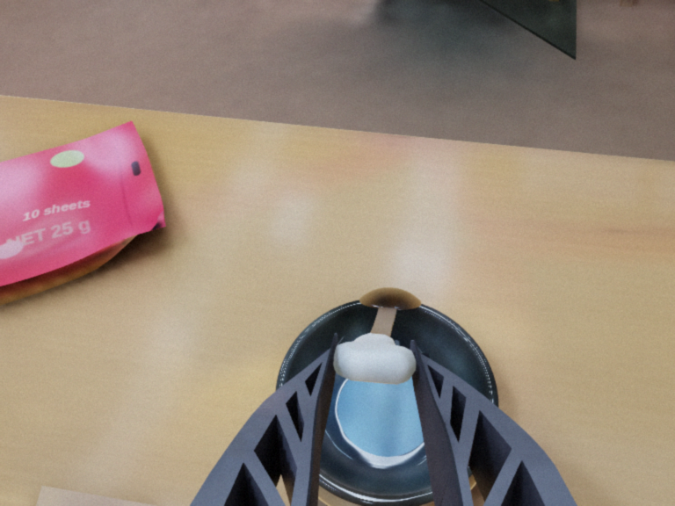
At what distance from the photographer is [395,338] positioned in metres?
0.280

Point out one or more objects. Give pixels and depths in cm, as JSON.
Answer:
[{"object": "long spoon", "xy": [362, 358], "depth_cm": 13.0}]

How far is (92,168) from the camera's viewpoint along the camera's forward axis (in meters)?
0.384

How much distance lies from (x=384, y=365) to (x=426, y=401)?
0.012 metres

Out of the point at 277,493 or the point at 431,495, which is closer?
the point at 277,493

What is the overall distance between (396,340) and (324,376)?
0.518 feet

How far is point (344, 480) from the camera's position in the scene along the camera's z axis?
23.4cm

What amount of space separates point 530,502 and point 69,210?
0.331 metres

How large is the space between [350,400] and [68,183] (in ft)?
0.775

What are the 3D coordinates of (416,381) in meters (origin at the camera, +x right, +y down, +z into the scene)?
(0.018, 0.030, 0.137)

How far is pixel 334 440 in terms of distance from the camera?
0.254 meters

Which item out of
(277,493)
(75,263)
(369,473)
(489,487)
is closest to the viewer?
(277,493)

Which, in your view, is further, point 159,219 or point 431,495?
point 159,219

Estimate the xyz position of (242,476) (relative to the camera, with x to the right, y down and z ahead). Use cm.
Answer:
(-1.7, 4.0, 10.4)

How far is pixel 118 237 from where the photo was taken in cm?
33.0

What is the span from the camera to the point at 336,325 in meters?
0.275

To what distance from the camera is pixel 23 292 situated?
0.329m

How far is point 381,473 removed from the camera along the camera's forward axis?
0.244m
